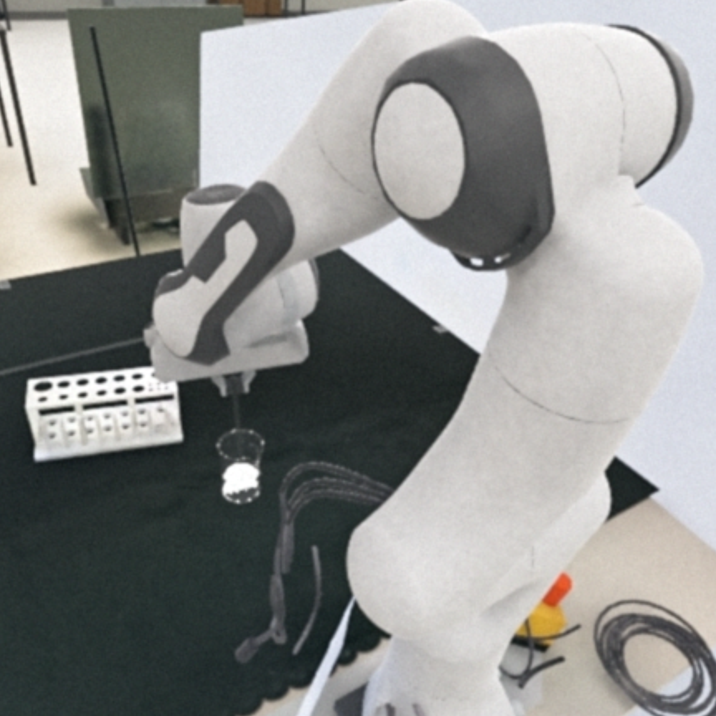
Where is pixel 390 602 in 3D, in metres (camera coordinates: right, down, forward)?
(0.024, 0.179, 0.478)

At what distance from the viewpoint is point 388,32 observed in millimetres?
421

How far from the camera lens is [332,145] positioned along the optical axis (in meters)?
0.474

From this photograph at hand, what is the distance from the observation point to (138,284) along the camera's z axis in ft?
4.950

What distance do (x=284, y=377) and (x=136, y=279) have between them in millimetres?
484

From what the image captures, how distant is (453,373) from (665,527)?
483 millimetres

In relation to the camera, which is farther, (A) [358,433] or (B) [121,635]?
(A) [358,433]

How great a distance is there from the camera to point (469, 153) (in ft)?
1.045

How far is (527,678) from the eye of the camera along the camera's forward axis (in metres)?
0.804

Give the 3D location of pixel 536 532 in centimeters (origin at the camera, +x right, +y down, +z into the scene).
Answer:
(12.5, 12.3, 46.2)

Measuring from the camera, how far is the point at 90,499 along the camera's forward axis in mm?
1001

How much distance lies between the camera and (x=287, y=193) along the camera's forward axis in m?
0.514

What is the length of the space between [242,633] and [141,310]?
0.800 meters

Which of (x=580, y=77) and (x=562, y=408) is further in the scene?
(x=562, y=408)

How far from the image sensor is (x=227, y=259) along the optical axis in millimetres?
563

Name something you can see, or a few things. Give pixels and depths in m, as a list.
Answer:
- white test tube rack (168, 420): 1.100 m
- clear glass beaker (244, 478): 0.988 m

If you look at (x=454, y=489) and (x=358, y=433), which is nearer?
(x=454, y=489)

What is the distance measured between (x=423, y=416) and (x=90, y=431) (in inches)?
23.14
